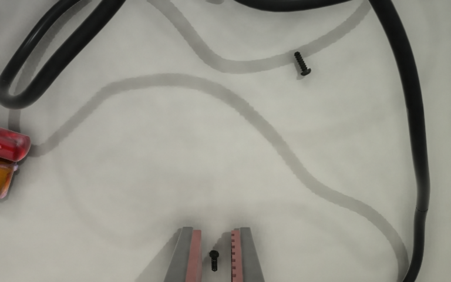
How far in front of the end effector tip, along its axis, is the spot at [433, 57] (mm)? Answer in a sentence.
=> The along-axis distance from the fingertips to the spot at [433, 57] works out to 10 millimeters.
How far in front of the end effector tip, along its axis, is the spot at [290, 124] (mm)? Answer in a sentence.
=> The along-axis distance from the fingertips to the spot at [290, 124] works out to 9 millimeters.
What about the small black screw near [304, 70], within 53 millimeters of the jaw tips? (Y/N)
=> N
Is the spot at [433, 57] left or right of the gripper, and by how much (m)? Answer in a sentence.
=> The lateral move that lines the hand up with the spot at [433, 57] is 0.076 meters to the right.
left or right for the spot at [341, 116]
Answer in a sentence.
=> Aligning the TCP with the spot at [341, 116] requires a shift to the right.
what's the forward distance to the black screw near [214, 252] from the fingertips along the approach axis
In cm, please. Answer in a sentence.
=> The forward offset of the black screw near [214, 252] from the gripper's fingertips along the approach axis is 0.5 centimeters.
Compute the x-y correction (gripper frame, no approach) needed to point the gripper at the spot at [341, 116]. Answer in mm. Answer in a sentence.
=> To line the gripper up with the spot at [341, 116] in its own frame, it should move 45 millimeters to the right and 51 millimeters up.
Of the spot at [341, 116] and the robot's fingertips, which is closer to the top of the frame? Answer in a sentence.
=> The spot at [341, 116] is nearer the top of the frame than the robot's fingertips.
